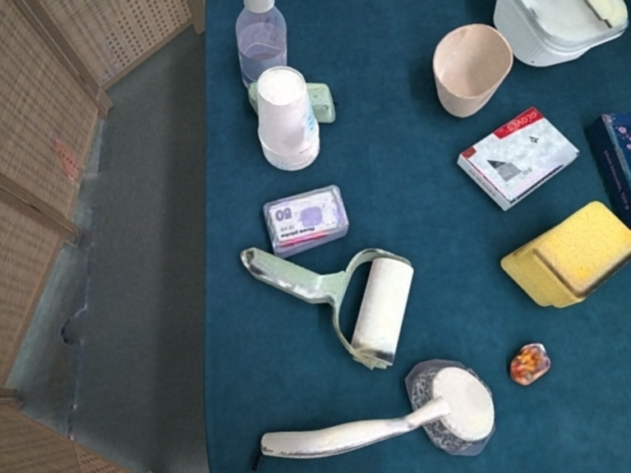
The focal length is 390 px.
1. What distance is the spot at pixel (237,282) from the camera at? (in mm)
436
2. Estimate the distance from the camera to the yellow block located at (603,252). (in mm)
386
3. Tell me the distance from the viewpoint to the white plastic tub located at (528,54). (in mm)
532
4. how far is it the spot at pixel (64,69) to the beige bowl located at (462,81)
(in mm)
1190
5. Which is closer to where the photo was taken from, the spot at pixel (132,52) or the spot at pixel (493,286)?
spot at pixel (493,286)
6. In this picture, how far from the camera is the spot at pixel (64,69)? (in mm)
1168
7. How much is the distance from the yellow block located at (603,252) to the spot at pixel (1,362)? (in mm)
1307
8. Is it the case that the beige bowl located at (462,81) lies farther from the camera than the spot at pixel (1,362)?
no
